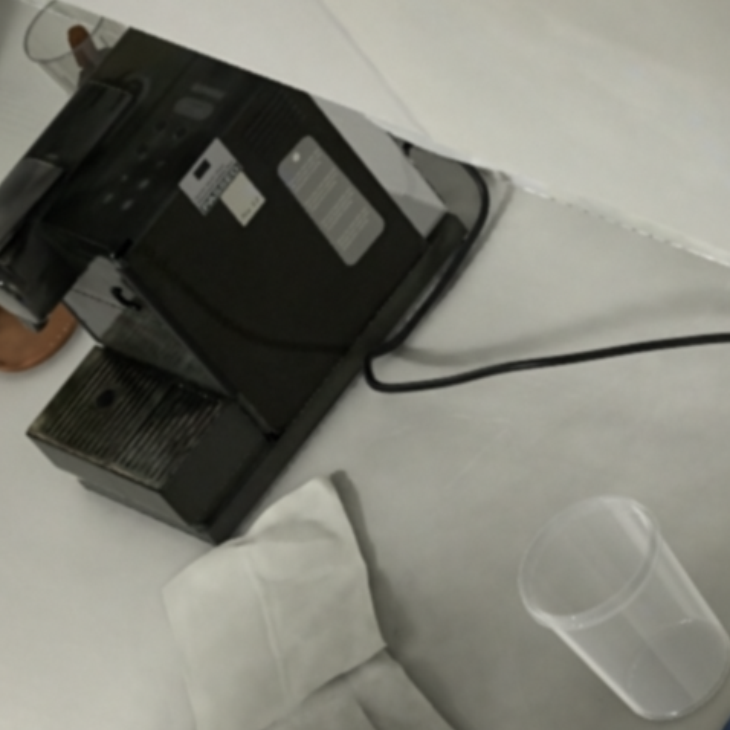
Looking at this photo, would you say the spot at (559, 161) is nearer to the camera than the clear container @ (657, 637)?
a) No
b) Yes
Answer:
b
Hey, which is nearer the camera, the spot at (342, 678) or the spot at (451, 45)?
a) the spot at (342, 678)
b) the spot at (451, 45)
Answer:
b
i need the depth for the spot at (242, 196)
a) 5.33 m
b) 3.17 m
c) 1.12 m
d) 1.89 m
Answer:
b
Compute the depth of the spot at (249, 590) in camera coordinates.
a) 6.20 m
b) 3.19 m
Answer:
b
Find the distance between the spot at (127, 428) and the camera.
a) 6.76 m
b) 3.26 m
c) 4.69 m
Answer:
b
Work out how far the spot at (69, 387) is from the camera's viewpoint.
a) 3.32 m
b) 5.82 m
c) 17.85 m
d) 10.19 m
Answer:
a
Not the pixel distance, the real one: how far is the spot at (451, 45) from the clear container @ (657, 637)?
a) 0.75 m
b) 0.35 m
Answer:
a
